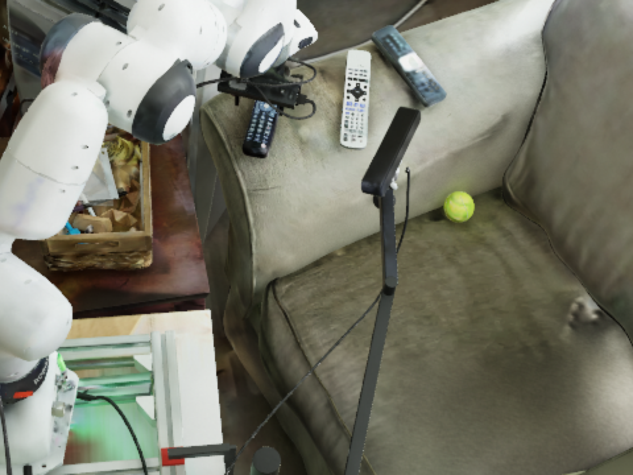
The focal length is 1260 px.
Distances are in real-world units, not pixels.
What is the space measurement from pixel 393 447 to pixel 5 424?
30.54 inches

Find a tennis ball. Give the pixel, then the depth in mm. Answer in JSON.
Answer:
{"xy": [464, 209], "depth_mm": 2537}

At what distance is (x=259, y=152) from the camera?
2.26 m

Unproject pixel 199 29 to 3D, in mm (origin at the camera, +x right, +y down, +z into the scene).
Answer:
(-157, -280, 1692)

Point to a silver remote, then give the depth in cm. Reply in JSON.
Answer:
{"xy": [352, 82], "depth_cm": 235.8}

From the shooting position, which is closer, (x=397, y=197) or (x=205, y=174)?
(x=397, y=197)

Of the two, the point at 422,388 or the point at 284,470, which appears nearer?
the point at 422,388

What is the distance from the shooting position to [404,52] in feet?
7.87

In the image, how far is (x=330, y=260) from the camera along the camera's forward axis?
8.196 feet

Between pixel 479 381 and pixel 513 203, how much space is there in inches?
15.06

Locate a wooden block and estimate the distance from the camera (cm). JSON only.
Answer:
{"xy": [81, 219], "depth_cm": 229.3}

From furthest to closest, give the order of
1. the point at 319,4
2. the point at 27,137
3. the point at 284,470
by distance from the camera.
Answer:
the point at 319,4 > the point at 284,470 > the point at 27,137

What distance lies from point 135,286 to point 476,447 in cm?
69.1

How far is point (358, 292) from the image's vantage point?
2.46 m

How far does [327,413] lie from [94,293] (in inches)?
19.43

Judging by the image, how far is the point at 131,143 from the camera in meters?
2.38

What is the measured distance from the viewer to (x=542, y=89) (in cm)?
247.9

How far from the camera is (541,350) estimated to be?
2427 millimetres

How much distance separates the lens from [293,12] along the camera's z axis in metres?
2.03

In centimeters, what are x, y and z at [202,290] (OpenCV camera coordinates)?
(-20.8, 9.7, 229.0)
